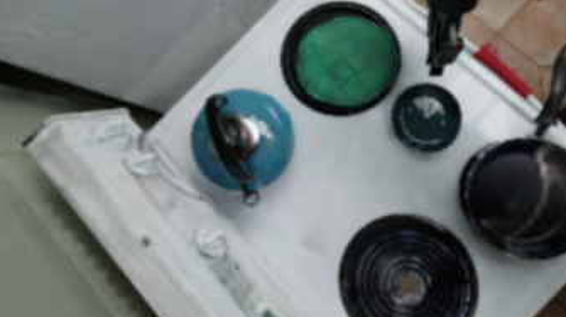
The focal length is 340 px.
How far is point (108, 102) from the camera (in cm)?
102.9
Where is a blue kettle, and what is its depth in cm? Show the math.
Location: (274, 132)
Endpoints: (214, 186), (270, 96)
Size in the image = √((270 - 214)² + (186 - 96)²) = 106 px
Actual size ≈ 19.1 cm
Distance from the camera = focal length × actual size / size in the image = 340 × 19.1 / 106 = 61.3 cm
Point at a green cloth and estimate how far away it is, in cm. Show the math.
Location: (333, 64)
Endpoints: (296, 61), (398, 61)
Size in the image = 398 - 296 = 102 px
Actual size ≈ 20.2 cm
Distance from the camera = focal length × actual size / size in the image = 340 × 20.2 / 102 = 67.3 cm
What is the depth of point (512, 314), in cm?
59.1
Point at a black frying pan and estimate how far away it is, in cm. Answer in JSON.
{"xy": [533, 194], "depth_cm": 60.3}
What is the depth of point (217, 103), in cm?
52.2
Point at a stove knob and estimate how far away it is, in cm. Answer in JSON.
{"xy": [141, 159], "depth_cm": 51.1}
